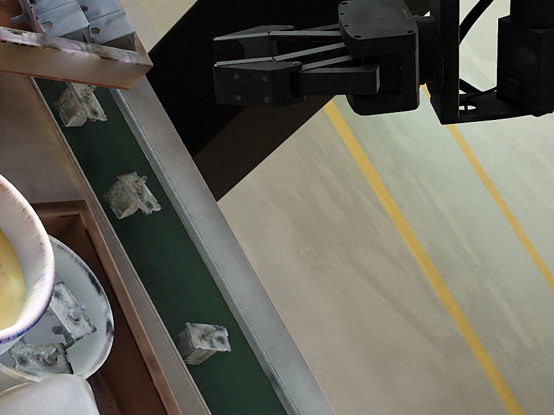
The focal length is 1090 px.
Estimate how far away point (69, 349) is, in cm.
75.8
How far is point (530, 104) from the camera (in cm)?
74.2
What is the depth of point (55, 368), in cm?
69.8
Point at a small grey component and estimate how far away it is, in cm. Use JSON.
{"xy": [122, 203], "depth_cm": 91.5}
